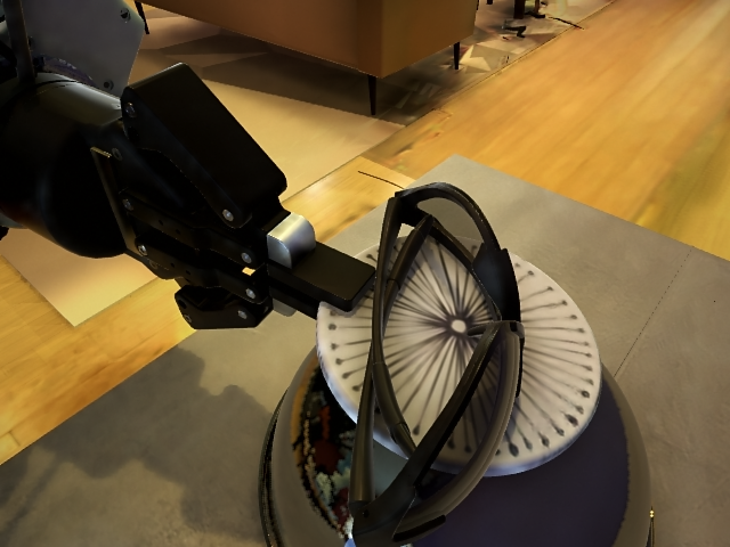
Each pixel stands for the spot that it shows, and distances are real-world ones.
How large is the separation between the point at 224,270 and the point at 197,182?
4.2 centimetres

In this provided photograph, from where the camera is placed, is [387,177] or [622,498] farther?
[387,177]

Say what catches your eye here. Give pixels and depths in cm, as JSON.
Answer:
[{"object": "black sunglasses", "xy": [454, 434], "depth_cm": 11.6}]

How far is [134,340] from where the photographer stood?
130.3 cm

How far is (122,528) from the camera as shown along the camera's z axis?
233 millimetres

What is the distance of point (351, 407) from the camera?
153 mm

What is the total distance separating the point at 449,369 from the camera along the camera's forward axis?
0.165 metres

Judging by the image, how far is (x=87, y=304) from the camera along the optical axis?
1382 millimetres

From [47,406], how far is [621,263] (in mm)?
1274

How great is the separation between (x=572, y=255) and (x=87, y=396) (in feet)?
3.924

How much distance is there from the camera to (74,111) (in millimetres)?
199

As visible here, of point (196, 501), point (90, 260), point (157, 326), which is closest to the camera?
point (196, 501)

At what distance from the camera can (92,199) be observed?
212mm

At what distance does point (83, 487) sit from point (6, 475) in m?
0.043

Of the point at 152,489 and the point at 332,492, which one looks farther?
the point at 152,489

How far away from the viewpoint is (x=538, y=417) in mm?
156

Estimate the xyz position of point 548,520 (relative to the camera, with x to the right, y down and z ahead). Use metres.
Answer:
(0.064, 0.086, 0.170)

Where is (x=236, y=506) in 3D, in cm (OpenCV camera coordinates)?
(-6.3, 11.5, 24.0)
